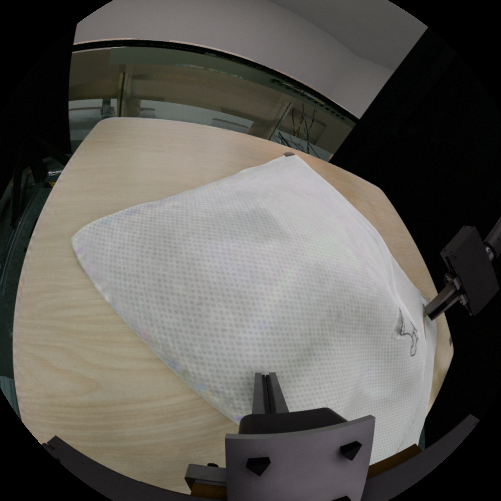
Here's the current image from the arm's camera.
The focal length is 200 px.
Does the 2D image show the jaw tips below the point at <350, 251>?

Yes

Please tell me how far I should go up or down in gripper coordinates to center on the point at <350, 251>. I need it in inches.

up: 3.6

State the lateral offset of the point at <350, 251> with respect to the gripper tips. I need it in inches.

right: 3.6

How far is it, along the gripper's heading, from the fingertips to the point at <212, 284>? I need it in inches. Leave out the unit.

0.9

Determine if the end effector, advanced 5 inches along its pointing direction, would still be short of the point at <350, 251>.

No

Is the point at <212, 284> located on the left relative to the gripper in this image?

Yes

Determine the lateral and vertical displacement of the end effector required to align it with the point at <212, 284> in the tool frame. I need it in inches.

left: 1.4, up: 2.6

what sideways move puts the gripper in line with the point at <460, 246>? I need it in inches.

right: 13.8

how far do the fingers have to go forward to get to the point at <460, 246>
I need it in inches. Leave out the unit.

3.4

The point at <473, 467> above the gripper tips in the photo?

No

